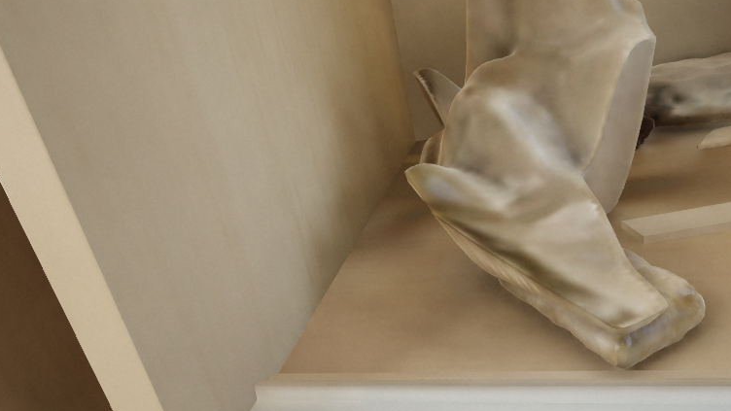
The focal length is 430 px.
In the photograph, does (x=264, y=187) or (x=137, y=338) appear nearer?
(x=137, y=338)

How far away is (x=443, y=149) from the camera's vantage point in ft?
0.67

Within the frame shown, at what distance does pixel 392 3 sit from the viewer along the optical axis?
0.50 m

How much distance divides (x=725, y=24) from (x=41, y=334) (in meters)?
0.62

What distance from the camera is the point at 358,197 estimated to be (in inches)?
11.48

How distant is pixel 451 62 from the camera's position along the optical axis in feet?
1.66

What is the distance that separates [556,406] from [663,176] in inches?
8.34

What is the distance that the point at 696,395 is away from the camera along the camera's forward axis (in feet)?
0.37

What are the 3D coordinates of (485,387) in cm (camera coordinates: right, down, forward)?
(3.6, 5.4, 12.8)

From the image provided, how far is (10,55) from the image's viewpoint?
8.6 cm

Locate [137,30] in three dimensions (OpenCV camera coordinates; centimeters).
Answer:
(-6.3, -4.8, 11.9)

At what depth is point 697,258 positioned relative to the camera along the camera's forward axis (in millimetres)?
178

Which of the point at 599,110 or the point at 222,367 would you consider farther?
the point at 599,110

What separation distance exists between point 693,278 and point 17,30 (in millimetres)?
223

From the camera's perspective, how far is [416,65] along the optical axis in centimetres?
51.6

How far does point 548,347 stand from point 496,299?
36 millimetres

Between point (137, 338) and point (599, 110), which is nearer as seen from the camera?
point (137, 338)

